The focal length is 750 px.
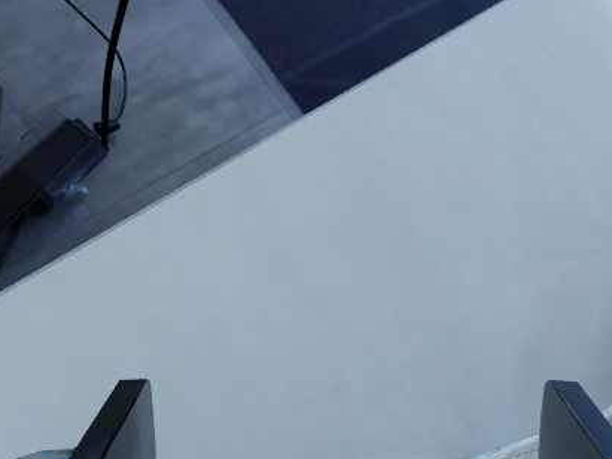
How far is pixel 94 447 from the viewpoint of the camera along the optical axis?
5.28 inches

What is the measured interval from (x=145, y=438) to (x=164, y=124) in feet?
4.055

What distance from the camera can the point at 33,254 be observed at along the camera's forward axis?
46.65 inches

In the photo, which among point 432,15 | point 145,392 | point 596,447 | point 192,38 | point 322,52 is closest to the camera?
point 596,447

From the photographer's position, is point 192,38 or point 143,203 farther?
point 192,38

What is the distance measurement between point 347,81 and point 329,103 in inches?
45.50

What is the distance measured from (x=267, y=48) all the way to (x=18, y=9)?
45.5cm

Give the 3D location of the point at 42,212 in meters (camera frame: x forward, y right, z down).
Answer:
(1.213, -0.420, -0.027)

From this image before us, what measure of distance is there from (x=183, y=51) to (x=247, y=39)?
5.42 inches

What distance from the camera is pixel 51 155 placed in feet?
3.811

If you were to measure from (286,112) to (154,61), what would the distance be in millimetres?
263

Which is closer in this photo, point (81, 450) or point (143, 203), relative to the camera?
point (81, 450)

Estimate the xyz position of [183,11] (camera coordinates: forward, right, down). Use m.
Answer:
(1.452, -0.233, -0.416)

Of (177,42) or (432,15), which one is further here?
(432,15)

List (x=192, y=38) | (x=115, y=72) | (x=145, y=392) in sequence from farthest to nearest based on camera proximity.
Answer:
(x=192, y=38) → (x=115, y=72) → (x=145, y=392)

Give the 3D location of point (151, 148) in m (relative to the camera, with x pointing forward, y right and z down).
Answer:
(1.325, -0.270, -0.142)

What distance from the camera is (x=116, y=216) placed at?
125.7cm

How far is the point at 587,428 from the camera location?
0.456 ft

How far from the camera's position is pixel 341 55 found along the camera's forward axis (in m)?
1.563

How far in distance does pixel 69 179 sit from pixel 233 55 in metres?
0.426

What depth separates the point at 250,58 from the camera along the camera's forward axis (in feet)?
4.831

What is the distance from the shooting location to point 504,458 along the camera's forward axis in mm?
327

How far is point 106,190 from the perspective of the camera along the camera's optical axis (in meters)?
1.267
